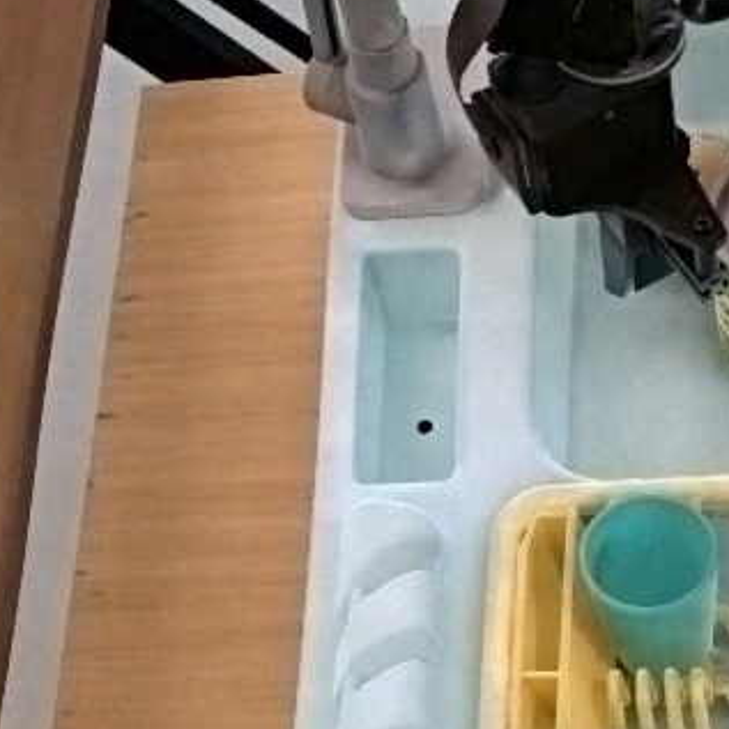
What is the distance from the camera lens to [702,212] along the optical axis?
0.736 m

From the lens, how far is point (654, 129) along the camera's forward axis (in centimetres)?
74.0

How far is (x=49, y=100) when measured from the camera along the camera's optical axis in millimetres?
896

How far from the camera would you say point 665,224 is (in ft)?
2.414

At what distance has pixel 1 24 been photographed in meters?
0.924

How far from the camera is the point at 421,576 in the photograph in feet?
2.453

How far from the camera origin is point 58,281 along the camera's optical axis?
858 millimetres

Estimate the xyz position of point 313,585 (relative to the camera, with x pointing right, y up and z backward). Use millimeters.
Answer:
(-16, -68, -769)

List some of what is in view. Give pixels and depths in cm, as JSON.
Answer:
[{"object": "teal cup", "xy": [626, 541], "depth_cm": 75.5}]

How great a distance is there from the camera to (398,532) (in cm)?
75.3

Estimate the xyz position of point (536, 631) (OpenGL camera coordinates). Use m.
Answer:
(0.052, -0.080, -0.752)
